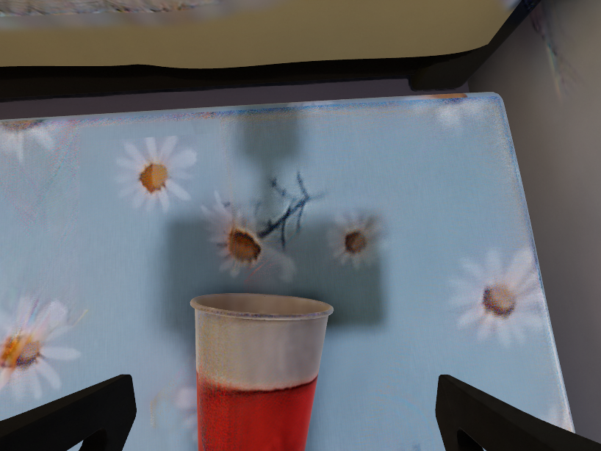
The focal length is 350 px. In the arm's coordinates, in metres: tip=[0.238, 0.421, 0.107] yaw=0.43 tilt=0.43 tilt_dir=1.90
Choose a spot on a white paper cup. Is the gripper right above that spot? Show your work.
White paper cup: pixel (275, 362)
Spot straight below the gripper: (288, 358)
Offset right in the picture: about -0.006 m
Offset up in the picture: about -0.002 m
Picture right, in the arm's axes = (cos(yaw), sin(yaw)) = (cos(0.43), sin(0.43)) = (0.909, 0.417)
Picture up, in the arm's axes = (-sin(yaw), cos(yaw)) = (-0.417, 0.909)
Move = offset right * picture right + offset up * picture up = -0.006 * (0.909, 0.417) + (-0.002) * (-0.417, 0.909) = (-0.005, -0.004) m
Target = tip + move = (0.238, 0.421) + (-0.005, -0.004) = (0.233, 0.417) m
Distance to move = sqrt((-0.005)^2 + (-0.004)^2) = 0.006 m
Lined up (within 0.02 m)? 0.006 < 0.02, so yes
